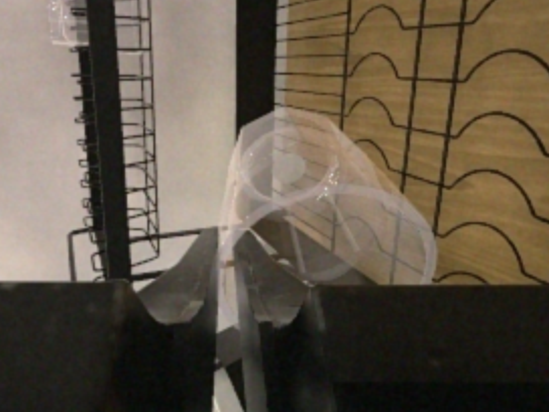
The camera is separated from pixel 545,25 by 29.8 cm.
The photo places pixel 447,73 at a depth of 36.6 cm.
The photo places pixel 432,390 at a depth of 3.4 cm.
